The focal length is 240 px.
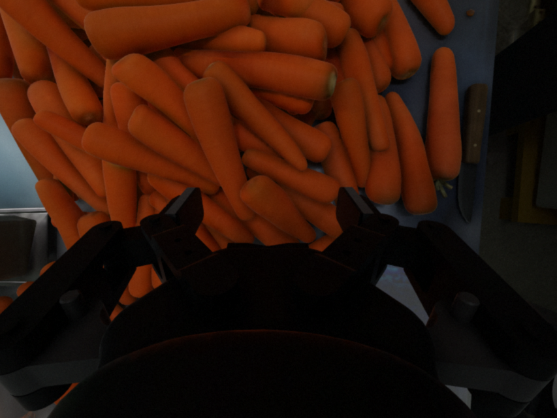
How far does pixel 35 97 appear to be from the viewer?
324 mm

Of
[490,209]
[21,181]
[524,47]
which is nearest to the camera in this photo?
[21,181]

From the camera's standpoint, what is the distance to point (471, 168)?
0.371 meters

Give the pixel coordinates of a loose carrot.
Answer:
[444,159]

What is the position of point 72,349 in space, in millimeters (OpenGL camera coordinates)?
(-53, -36, -58)

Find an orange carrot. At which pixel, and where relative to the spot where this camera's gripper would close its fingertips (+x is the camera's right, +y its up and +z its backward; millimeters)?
(280, 65), offset (8, 157, -117)

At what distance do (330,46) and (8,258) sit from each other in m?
0.617

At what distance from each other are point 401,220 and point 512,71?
534 mm

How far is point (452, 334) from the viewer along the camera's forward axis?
65 millimetres

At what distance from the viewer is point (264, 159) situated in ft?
1.042

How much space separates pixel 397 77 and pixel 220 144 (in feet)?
0.950

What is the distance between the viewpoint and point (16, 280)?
419mm

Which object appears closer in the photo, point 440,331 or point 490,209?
point 440,331

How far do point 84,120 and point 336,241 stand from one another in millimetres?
424

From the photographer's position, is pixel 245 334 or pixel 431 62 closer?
pixel 245 334

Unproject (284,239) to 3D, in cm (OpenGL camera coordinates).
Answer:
(0.7, -4.6, -36.1)

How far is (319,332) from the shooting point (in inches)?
2.25

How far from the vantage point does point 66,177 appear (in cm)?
34.4

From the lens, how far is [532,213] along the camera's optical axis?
1.063 m
